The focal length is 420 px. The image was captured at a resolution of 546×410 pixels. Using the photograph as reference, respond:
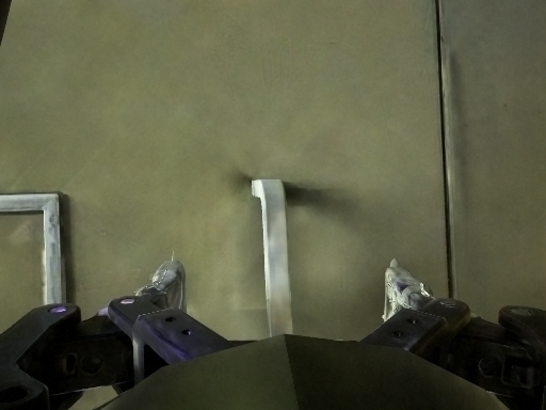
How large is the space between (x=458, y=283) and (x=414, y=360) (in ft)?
0.611

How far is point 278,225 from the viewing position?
6.67 inches

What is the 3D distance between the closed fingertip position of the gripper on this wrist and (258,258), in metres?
0.021

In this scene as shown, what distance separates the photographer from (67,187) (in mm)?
186

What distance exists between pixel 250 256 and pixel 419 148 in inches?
3.99

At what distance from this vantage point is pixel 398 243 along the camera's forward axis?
0.210 metres

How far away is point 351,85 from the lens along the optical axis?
0.208 metres

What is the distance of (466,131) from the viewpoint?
218 millimetres

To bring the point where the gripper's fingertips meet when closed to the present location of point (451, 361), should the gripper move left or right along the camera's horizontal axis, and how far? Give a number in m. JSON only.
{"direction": "right", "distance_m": 0.046}

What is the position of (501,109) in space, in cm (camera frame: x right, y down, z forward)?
(12.1, -5.0, 22.1)

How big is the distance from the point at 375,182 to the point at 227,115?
8.0cm

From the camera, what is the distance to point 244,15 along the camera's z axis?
7.87 inches

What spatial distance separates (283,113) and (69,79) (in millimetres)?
97

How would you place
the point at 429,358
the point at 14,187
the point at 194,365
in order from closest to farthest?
the point at 194,365 → the point at 429,358 → the point at 14,187

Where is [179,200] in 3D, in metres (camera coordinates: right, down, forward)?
(-0.043, -0.002, 0.193)

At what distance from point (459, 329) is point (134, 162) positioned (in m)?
0.146

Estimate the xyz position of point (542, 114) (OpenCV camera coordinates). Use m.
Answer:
(0.145, -0.049, 0.226)

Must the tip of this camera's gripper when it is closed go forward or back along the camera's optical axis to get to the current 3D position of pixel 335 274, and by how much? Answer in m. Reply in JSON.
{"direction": "forward", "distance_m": 0.020}

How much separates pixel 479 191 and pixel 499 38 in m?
0.082

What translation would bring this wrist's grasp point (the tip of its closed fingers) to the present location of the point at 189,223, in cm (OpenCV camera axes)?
(-4.4, -2.7, 0.9)

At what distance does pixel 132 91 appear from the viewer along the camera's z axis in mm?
191

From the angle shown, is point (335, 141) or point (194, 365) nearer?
point (194, 365)

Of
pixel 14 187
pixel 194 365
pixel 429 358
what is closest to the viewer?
pixel 194 365

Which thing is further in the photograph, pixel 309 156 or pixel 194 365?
pixel 309 156

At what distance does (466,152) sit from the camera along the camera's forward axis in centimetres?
21.7

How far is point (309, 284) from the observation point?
0.663 feet

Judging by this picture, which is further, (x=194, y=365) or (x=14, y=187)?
(x=14, y=187)
